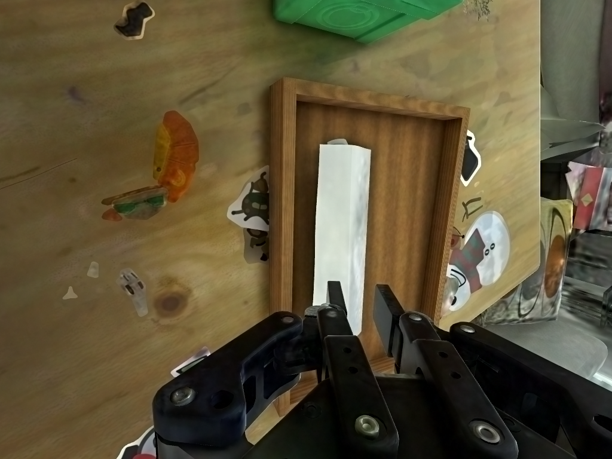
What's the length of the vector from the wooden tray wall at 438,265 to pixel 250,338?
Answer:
approx. 21.2 cm
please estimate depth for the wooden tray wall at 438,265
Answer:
approx. 26.1 cm
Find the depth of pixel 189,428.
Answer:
approx. 6.9 cm
